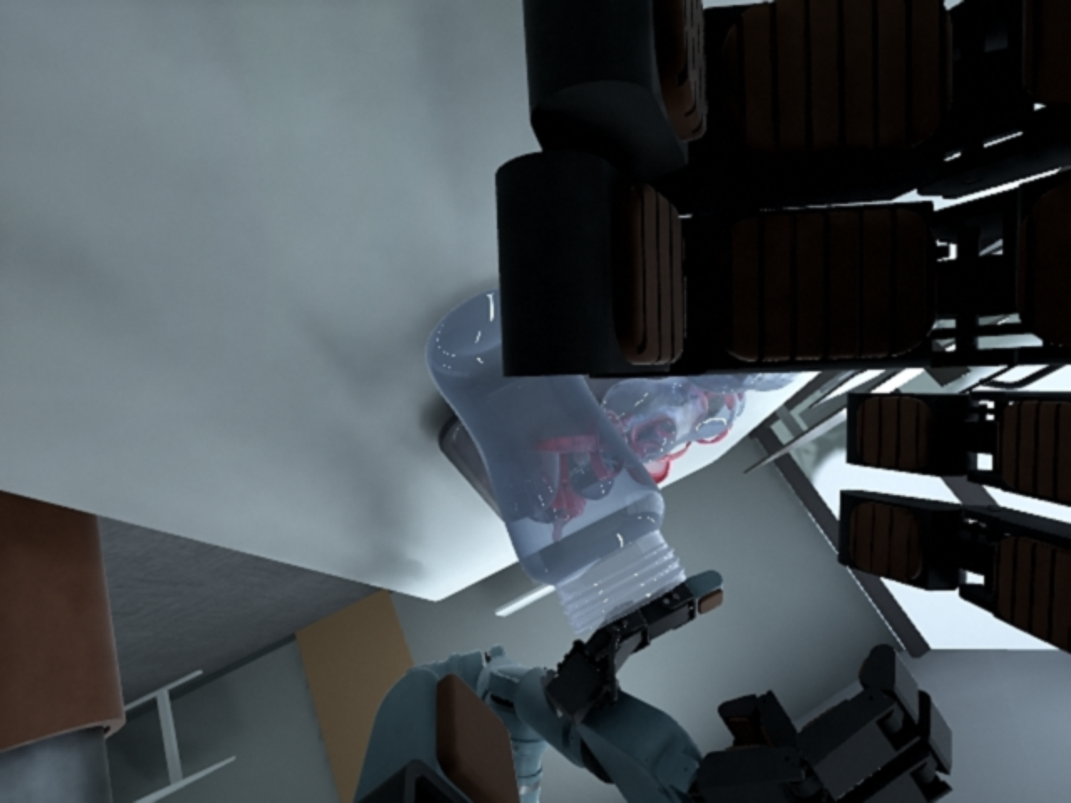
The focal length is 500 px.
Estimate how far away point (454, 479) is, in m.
0.439
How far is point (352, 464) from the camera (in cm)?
31.7
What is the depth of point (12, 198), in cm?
11.4
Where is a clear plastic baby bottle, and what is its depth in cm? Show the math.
Position in the image: (561, 519)
Edges: (474, 296), (632, 611)
Span in pixels = sqrt((632 - 474)^2 + (611 - 296)^2) = 352 px
Physical span: about 13.9 cm
Distance from the camera = focal length * physical span / span in pixels = 500 * 13.9 / 352 = 19.7 cm
